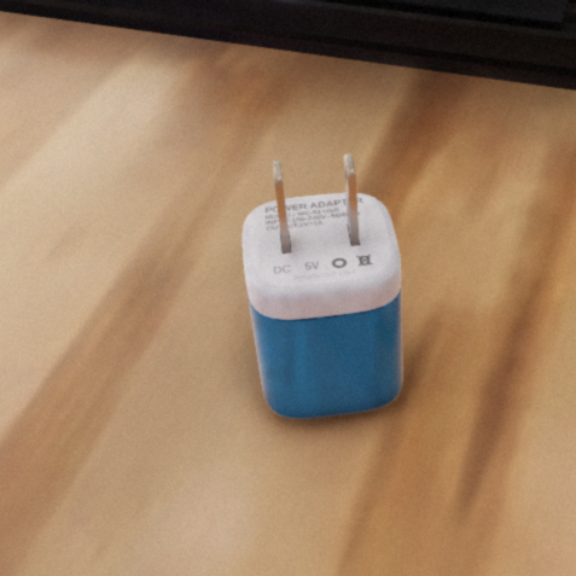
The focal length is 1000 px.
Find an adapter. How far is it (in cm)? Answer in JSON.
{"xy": [332, 359], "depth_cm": 18.8}
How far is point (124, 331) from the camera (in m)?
0.218
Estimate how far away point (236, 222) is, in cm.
24.6
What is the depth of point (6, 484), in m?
0.188
